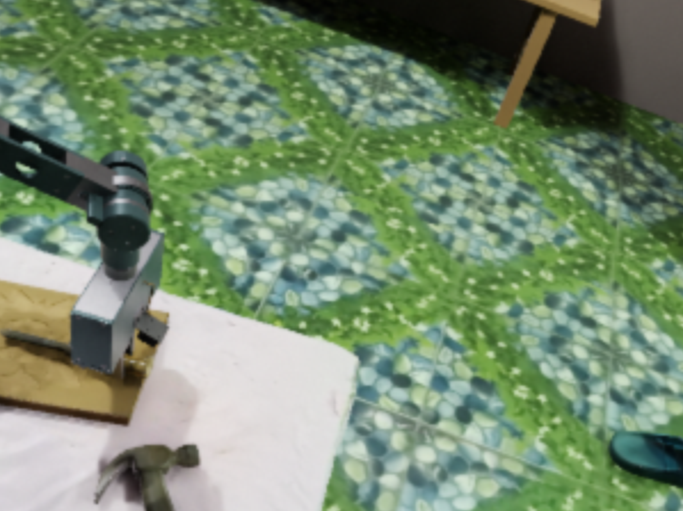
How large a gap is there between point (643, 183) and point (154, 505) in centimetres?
206.8

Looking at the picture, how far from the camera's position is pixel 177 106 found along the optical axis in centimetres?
224.1

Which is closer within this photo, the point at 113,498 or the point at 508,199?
the point at 113,498

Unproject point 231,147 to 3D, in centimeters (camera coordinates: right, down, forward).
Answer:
(-28.3, -28.1, 216.8)

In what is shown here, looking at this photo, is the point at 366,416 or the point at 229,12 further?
the point at 229,12

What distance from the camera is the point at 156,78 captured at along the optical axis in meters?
2.311

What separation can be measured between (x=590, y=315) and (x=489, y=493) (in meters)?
0.647

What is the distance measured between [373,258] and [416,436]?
51.4 centimetres

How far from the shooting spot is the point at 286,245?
76.52 inches

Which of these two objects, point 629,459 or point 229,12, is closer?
point 629,459

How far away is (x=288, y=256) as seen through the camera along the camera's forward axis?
1917 mm

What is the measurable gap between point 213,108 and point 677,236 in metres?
1.387

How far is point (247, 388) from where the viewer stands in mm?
1043

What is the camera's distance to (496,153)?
96.14 inches

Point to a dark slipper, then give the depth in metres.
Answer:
[624, 450], 1.684 metres

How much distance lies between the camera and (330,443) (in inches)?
39.71

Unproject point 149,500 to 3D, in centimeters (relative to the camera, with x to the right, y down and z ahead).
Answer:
(-20.8, 26.9, 87.7)

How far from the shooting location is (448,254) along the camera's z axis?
2.056 metres
